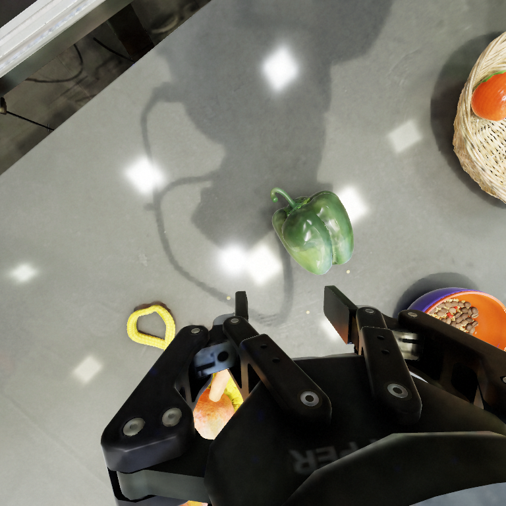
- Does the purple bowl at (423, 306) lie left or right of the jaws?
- right
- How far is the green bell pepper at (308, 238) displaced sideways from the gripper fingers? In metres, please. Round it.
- right by 0.04 metres
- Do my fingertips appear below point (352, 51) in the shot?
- yes
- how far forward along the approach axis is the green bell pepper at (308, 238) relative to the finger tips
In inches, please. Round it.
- 3 inches
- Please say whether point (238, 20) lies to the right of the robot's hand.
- no
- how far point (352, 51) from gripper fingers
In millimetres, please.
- 300 millimetres
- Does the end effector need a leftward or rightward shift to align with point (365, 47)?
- right
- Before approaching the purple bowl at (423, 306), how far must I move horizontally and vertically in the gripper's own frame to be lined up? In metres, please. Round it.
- right by 0.21 metres, down by 0.07 metres
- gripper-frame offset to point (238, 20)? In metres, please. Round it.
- left by 0.03 metres, up by 0.25 metres, forward by 0.16 metres
